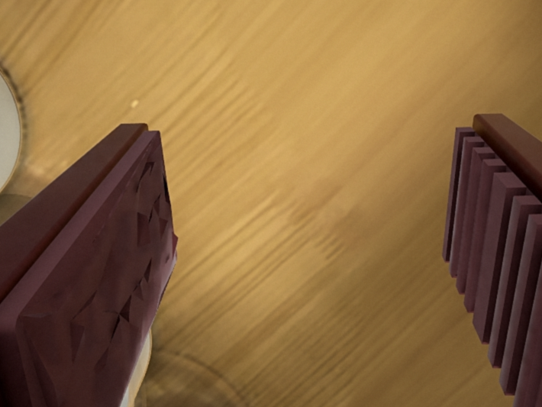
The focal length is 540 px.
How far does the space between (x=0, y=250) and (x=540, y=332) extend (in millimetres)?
47

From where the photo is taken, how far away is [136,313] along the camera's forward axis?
0.063 metres

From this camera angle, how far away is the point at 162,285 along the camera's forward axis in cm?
7.5

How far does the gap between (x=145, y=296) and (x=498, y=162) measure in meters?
0.044

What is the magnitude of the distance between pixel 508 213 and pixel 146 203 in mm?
42

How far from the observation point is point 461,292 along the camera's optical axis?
0.236 feet

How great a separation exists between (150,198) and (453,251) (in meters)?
0.042

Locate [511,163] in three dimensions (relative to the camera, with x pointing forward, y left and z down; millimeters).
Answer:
(61, -27, -5)

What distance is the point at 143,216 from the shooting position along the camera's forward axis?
0.065 m

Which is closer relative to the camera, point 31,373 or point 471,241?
point 31,373

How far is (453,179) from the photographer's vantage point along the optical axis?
0.074 m

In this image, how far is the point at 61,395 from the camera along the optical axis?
4.3cm

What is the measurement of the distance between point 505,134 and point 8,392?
58 mm

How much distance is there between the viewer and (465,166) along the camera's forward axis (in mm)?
69

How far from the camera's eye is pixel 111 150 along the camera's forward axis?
67 mm

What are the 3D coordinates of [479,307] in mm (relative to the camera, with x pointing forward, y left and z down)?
(64, -25, 12)

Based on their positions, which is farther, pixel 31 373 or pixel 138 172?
pixel 138 172

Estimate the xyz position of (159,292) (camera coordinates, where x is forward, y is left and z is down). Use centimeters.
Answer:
(7.2, 1.5, 1.2)

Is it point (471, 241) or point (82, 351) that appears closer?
point (82, 351)

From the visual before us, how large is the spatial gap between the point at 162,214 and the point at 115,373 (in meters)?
0.025

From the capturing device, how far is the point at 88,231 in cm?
5.0
